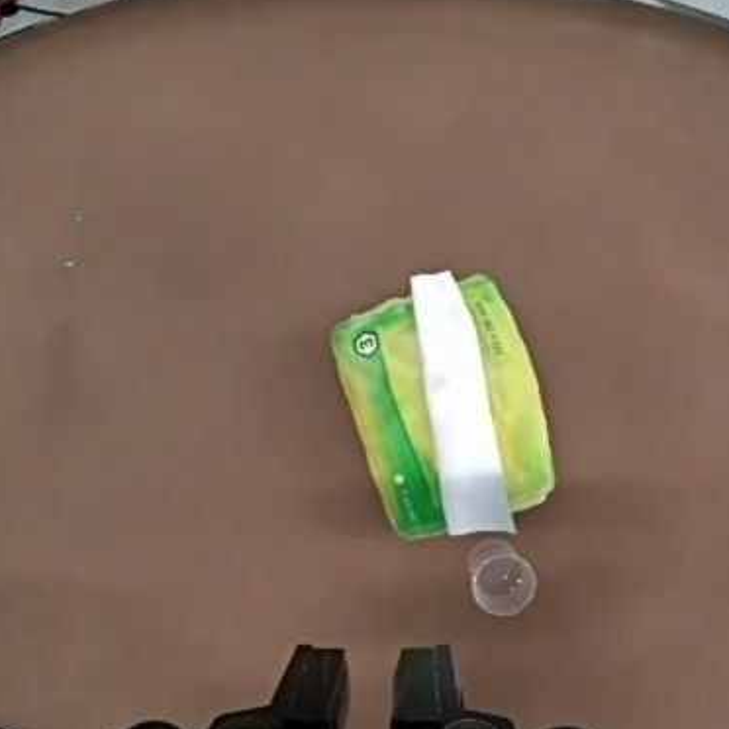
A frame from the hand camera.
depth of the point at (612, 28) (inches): 14.7
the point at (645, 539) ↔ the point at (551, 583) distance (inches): 2.9
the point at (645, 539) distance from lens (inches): 13.6
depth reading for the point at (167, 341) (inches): 15.0
